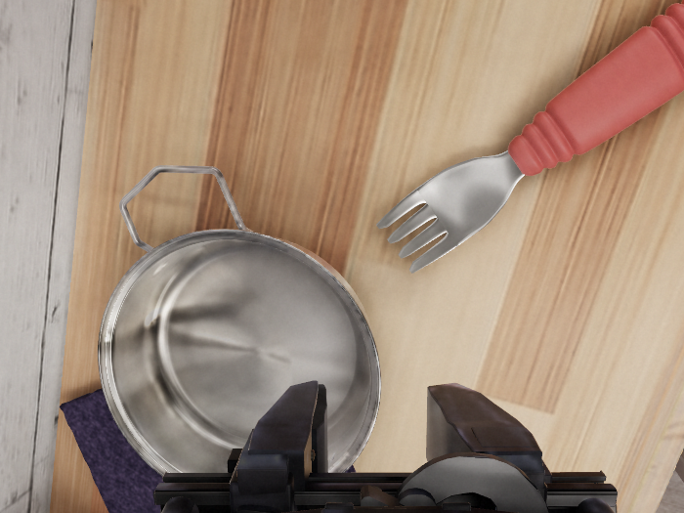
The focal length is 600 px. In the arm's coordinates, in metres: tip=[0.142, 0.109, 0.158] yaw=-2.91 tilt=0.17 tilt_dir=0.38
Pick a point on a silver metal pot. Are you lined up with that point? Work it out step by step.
Silver metal pot: at (166, 372)
Where the gripper would land: (397, 346)
Error right in the picture ≈ -0.094 m
Error up in the picture ≈ -0.014 m
Picture right, in the arm's axes = (cos(yaw), sin(yaw)) = (cos(-2.91), sin(-2.91)) = (-0.973, -0.230)
Picture up, in the arm's axes = (-sin(yaw), cos(yaw)) = (0.230, -0.973)
Move = error right · picture right + error up · picture up = -0.094 · (-0.973, -0.230) + (-0.014) · (0.230, -0.973) = (0.088, 0.035) m
New position = tip + move = (0.142, 0.109) + (0.088, 0.035) = (0.230, 0.144) m
Length of the move = √(0.088² + 0.035²) = 0.095 m
Lined up (within 0.02 m)? 0.095 ≥ 0.02, so no
